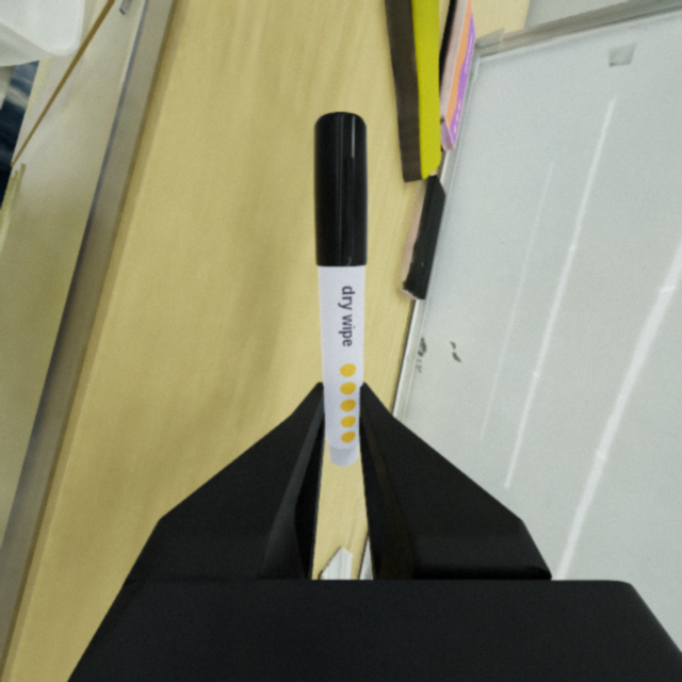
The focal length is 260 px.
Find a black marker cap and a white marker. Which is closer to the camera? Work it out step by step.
Black marker cap: pixel (342, 128), depth ≈ 7.2 cm
White marker: pixel (342, 346), depth ≈ 9.4 cm
Comparison: 7.2 < 9.4
Closer: black marker cap
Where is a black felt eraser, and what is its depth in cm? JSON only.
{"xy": [416, 272], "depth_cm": 27.3}
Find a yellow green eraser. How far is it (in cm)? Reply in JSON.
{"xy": [423, 117], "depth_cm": 21.8}
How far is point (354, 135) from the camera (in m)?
0.07
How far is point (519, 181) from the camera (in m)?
0.29
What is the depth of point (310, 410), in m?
0.08
